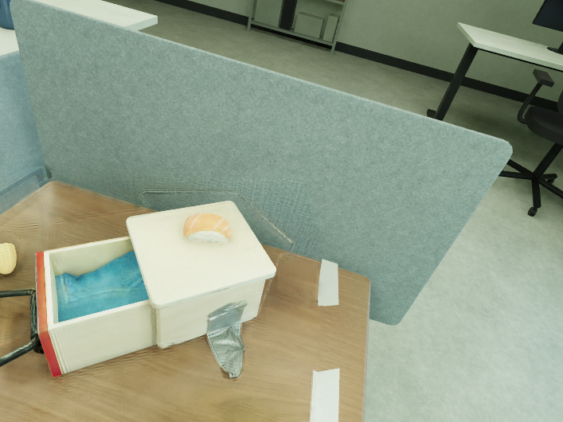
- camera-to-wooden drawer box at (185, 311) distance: 429 millimetres
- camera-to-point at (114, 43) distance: 502 millimetres
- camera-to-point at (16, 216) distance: 572 millimetres
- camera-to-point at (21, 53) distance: 543 millimetres
